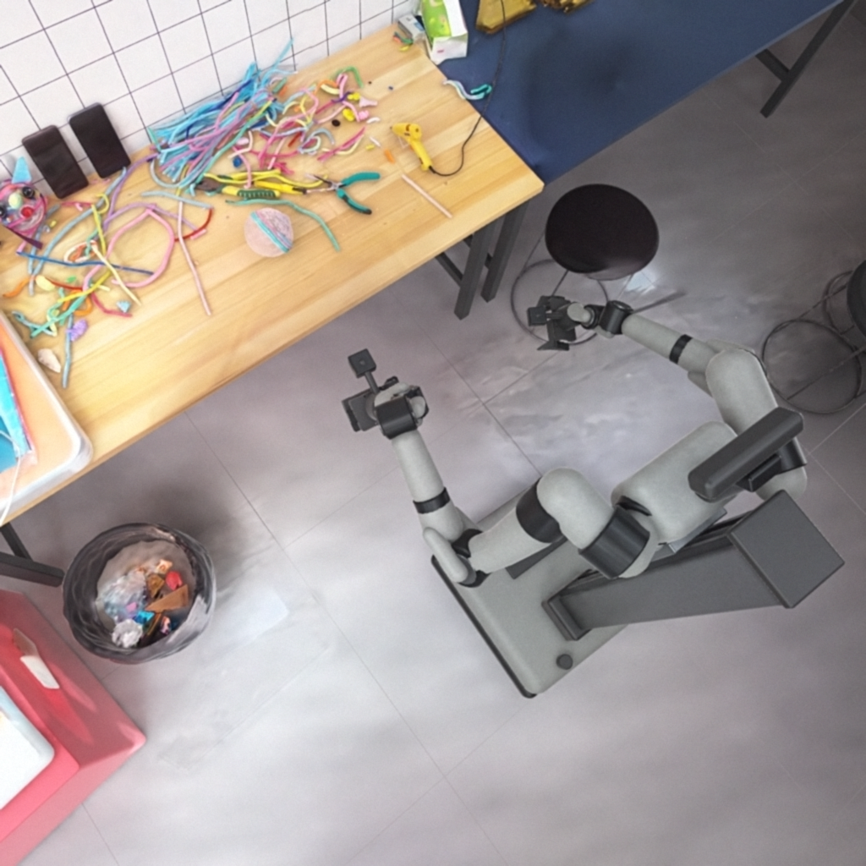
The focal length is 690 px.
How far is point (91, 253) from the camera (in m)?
1.49
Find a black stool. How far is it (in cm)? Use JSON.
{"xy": [586, 245], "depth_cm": 196.1}
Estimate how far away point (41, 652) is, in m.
1.73
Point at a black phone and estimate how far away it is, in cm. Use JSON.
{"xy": [63, 184], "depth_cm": 151.4}
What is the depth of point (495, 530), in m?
1.12
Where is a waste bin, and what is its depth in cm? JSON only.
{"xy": [121, 594], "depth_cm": 178.8}
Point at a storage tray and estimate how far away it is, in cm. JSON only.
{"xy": [28, 383], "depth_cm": 134.7}
